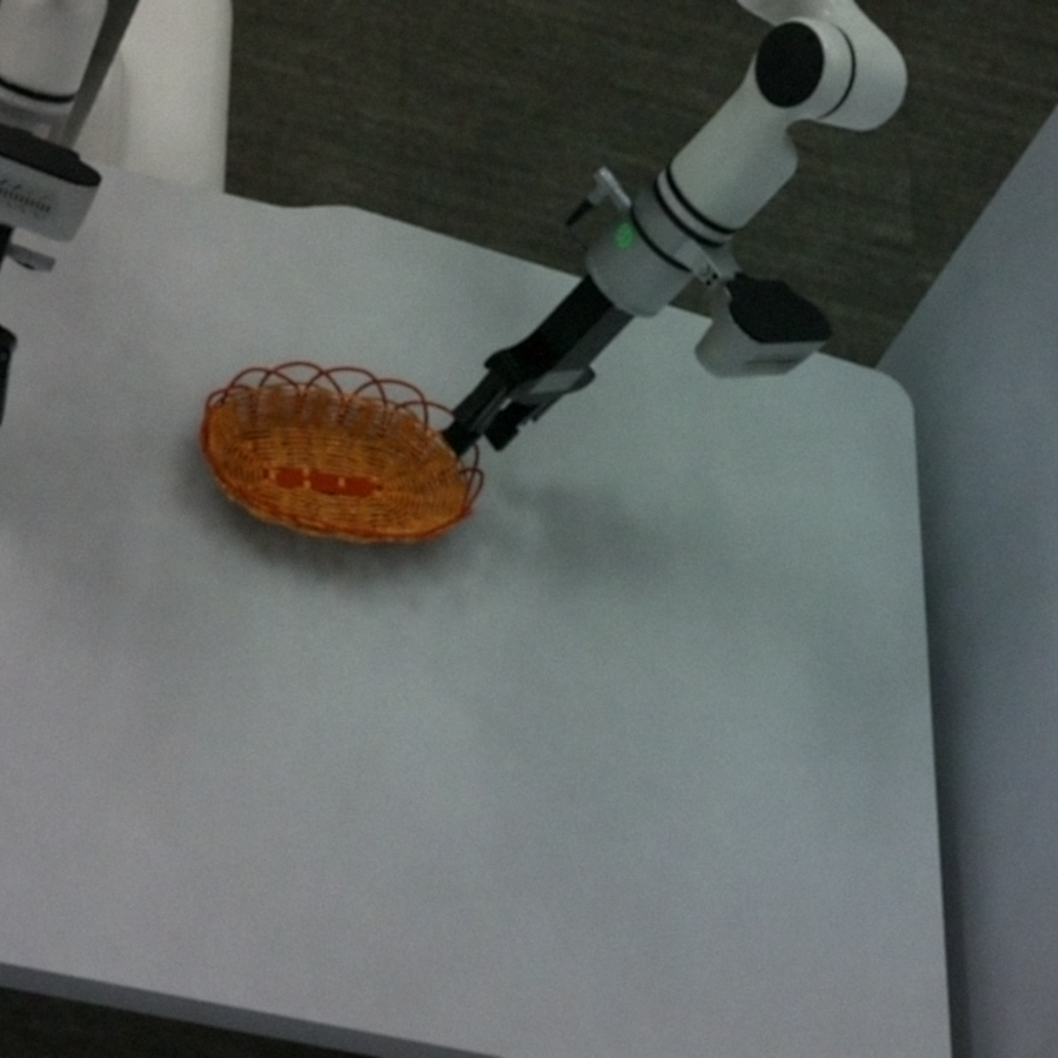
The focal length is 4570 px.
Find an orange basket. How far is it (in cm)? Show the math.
Location: (360, 488)
Edges: (199, 429), (483, 475)
Apparent size = √((483 - 199)² + (475 - 429)²) = 288 px
Physical size ≈ 17.8 cm
Depth = focal length × physical size / apparent size = 4570 × 17.8 / 288 = 282.5 cm
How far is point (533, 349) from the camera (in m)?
2.774
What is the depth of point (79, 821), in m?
2.603
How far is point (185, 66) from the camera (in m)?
3.567
